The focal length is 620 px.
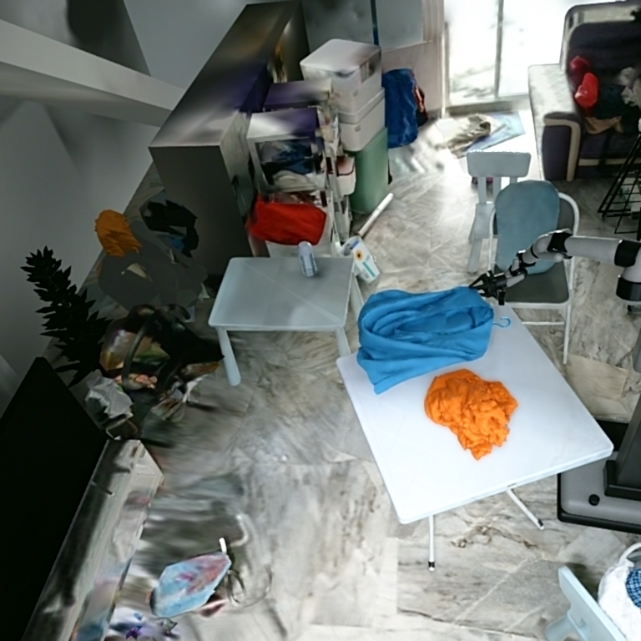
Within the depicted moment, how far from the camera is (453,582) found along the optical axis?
8.355ft

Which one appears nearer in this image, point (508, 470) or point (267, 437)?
point (508, 470)

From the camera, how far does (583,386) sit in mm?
3088

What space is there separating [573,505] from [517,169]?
6.227 feet

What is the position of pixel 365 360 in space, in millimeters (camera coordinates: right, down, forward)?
(167, 148, 2296)

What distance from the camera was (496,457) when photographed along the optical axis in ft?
6.851

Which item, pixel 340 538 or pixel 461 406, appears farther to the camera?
pixel 340 538

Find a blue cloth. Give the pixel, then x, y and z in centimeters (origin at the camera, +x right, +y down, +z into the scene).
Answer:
(434,336), at (42.5, 6.1, 229.5)

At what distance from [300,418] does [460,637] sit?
1270mm

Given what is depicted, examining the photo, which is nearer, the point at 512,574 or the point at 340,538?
the point at 512,574

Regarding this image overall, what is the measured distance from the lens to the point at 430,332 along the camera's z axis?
2332 mm

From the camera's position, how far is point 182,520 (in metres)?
2.927

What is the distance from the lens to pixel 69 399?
252.5cm

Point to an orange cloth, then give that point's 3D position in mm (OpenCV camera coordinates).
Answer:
(474,405), at (528, 290, 2108)

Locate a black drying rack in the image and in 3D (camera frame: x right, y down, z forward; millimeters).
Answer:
(607, 212), at (1784, -673, 3829)

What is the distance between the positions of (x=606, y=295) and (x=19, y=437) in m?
3.024

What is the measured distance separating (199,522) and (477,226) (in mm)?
2212

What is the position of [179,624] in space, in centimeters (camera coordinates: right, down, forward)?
(-59.5, 128.7, 260.2)

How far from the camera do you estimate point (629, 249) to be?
6.118 feet

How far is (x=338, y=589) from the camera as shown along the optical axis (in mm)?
2600
